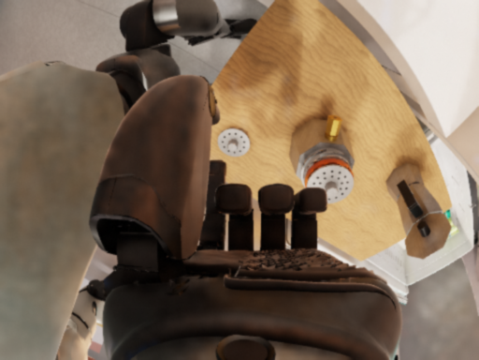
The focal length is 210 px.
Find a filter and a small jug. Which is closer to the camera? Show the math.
Filter: at (235, 142), depth ≈ 25.0 cm
Small jug: at (429, 219), depth ≈ 16.2 cm
Compare the depths: 16.2 < 25.0
Closer to the camera: small jug
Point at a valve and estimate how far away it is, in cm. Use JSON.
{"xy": [337, 121], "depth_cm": 18.3}
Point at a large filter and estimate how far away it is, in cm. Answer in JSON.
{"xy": [342, 185], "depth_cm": 19.2}
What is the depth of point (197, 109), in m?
0.066
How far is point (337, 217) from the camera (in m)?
0.330
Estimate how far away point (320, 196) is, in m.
0.098
